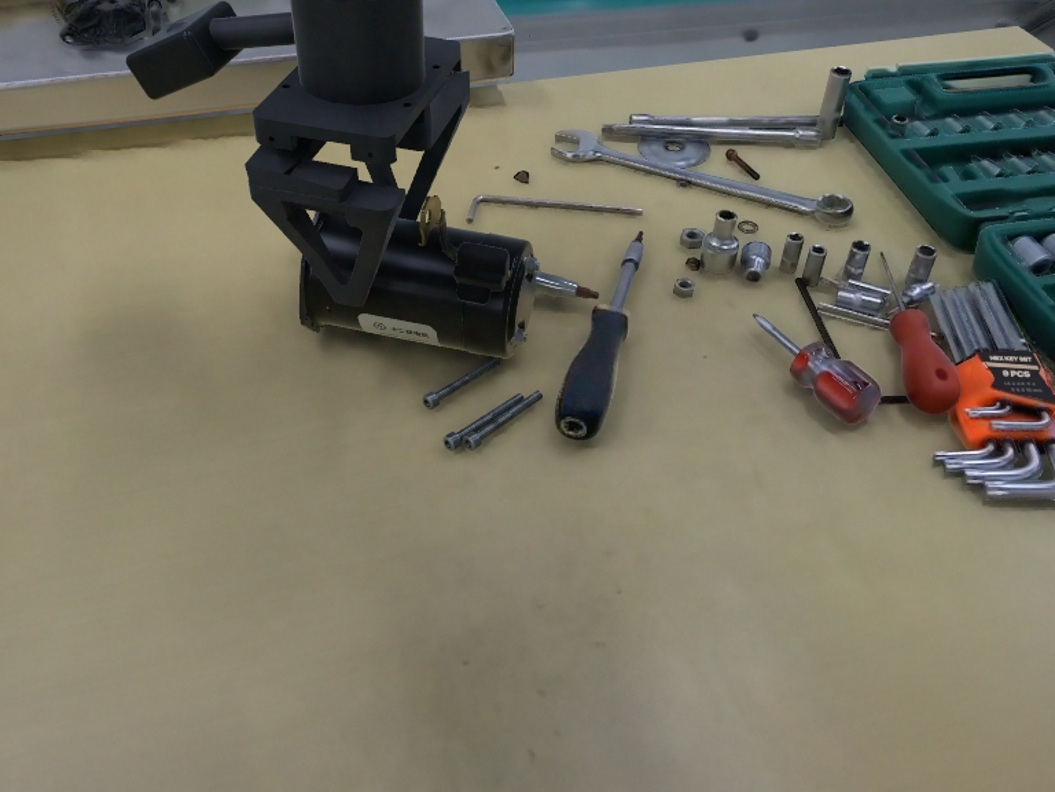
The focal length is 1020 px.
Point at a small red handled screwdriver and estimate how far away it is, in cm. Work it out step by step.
Pixel: (842, 377)
Opposite edges: (796, 383), (826, 345)
Size in the image = sqrt((826 - 796)^2 + (383 - 345)^2) = 48 px
Real size ≈ 2.5 cm
Depth = focal length * real size / size in the image = 1020 * 2.5 / 48 = 53.1 cm
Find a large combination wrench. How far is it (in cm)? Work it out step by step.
Pixel: (838, 205)
Opposite edges: (578, 147), (852, 212)
Size in the image = sqrt((852 - 578)^2 + (212 - 147)^2) = 282 px
Real size ≈ 18.7 cm
Depth = focal length * real size / size in the image = 1020 * 18.7 / 282 = 67.6 cm
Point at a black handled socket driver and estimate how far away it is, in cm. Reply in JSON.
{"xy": [592, 384], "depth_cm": 49.8}
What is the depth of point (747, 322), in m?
0.578
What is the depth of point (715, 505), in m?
0.478
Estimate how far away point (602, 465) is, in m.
0.494
